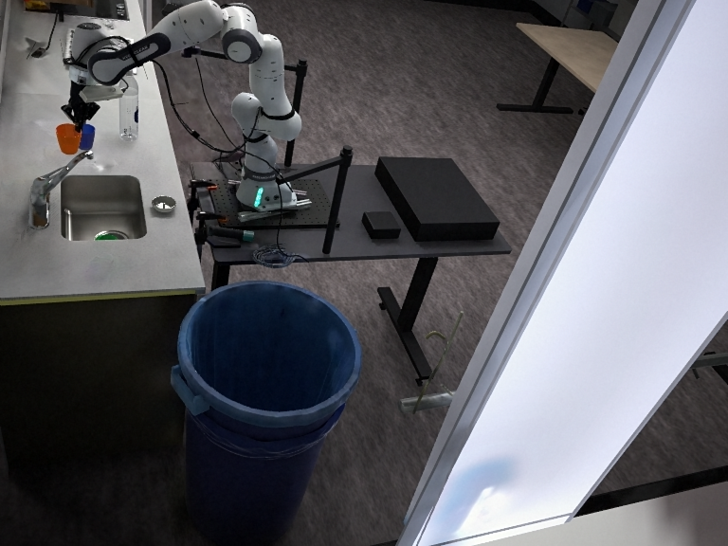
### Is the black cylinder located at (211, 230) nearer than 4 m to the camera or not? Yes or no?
yes

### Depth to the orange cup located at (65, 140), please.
2.2 m

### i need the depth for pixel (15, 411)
2.3 m

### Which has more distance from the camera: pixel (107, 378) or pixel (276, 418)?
pixel (107, 378)

